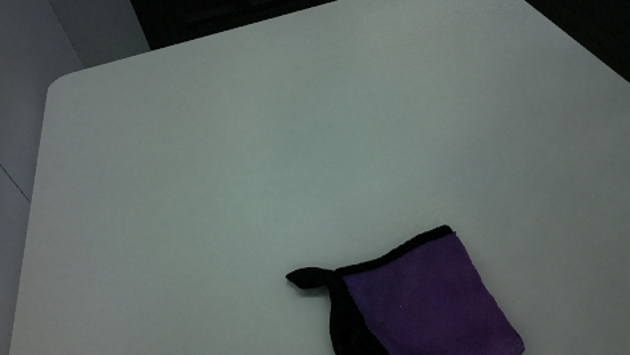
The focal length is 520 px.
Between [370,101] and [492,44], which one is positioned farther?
[492,44]

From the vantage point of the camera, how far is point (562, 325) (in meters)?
0.36

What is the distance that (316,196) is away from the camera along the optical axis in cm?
46.8

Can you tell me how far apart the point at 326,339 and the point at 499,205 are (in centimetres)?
18.2

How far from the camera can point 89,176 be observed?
529 mm

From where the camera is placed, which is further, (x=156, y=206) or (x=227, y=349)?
(x=156, y=206)

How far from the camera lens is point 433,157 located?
0.48m

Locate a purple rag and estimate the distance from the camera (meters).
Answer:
[371, 322], 0.359 meters

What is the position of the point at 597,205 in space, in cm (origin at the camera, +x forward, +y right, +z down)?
(42.0, 22.6, 2.2)

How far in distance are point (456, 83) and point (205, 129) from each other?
27.0 centimetres

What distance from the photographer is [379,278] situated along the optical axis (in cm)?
38.7

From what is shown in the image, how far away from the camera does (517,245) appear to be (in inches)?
15.92

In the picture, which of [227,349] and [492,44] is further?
[492,44]

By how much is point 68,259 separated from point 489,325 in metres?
0.35

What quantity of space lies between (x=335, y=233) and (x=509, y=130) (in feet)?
0.64

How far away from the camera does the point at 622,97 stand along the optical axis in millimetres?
501

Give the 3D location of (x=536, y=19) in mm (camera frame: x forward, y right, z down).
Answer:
(612, 258, -185)

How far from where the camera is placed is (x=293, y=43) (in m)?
0.65
